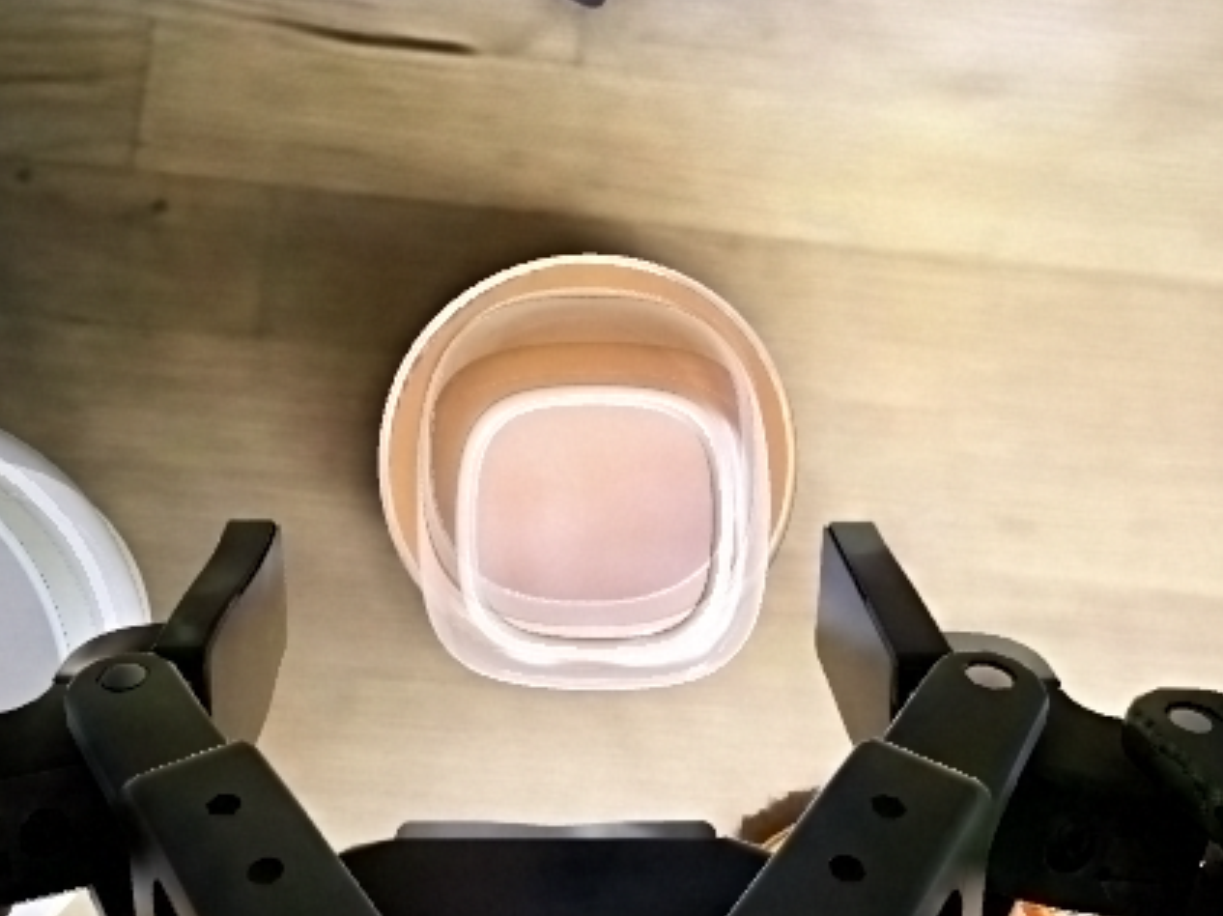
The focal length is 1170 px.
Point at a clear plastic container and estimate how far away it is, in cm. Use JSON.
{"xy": [528, 427], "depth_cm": 16.2}
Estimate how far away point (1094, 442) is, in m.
0.252
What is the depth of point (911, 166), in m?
0.257
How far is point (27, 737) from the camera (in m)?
0.122
